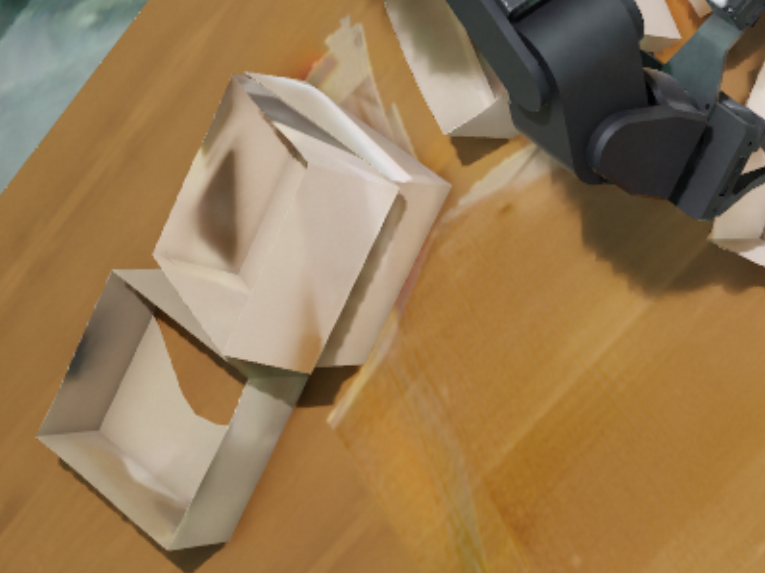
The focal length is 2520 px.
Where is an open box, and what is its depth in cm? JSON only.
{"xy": [160, 477], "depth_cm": 193.2}
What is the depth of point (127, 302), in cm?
189.1
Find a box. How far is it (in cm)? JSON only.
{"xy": [304, 199], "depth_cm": 167.5}
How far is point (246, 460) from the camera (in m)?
1.852
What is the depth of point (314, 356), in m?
1.746
